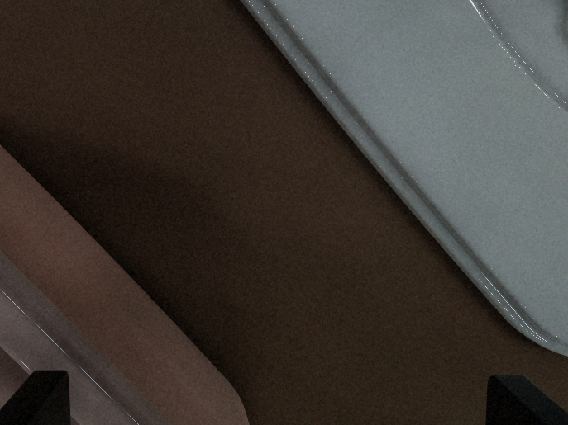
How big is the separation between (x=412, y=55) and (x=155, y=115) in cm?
11.4

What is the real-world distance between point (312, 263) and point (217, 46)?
10.9cm

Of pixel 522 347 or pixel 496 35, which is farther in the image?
pixel 522 347

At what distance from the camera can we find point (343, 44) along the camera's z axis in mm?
256

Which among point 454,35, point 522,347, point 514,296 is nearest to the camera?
point 454,35

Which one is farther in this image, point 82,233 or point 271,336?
point 271,336

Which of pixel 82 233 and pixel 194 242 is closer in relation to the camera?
pixel 82 233

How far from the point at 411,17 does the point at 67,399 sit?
20.1 cm

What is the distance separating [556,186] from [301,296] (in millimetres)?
123

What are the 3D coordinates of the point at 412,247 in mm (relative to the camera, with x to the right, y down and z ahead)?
(60, 17, 298)

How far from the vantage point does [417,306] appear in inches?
11.94

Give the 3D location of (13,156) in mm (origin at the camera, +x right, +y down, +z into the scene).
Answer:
(-123, -25, 275)

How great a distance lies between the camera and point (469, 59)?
261mm

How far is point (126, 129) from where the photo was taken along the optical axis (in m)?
0.277

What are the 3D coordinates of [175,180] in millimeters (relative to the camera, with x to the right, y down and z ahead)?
(-50, -15, 283)

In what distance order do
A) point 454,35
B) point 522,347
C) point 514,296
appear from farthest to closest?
point 522,347
point 514,296
point 454,35

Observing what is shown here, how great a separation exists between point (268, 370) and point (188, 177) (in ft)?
0.335

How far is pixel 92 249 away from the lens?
0.261 meters

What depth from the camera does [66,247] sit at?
23.2cm

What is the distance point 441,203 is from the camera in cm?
27.3

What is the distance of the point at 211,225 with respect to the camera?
0.288 m

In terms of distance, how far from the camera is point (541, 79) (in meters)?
0.271

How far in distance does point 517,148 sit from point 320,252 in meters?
0.097
